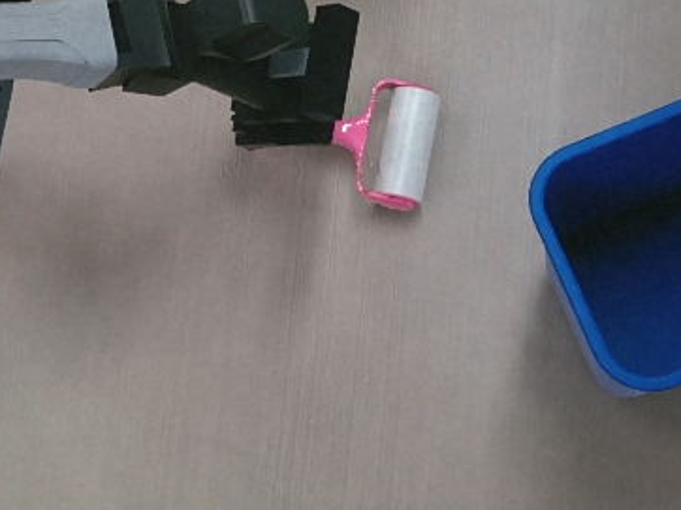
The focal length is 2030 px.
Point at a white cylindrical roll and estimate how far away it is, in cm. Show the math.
Pixel: (405, 181)
Endpoints: (397, 199), (418, 86)
Span in the image = √((418 − 397)² + (199 − 86)²) = 115 px
Physical span ≈ 10.3 cm
Depth = focal length × physical span / span in the image = 2030 × 10.3 / 115 = 181.8 cm
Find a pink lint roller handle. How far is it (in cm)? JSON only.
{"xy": [343, 130], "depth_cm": 179.2}
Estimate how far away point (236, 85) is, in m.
1.644
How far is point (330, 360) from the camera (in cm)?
178.5
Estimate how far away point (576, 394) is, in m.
1.753
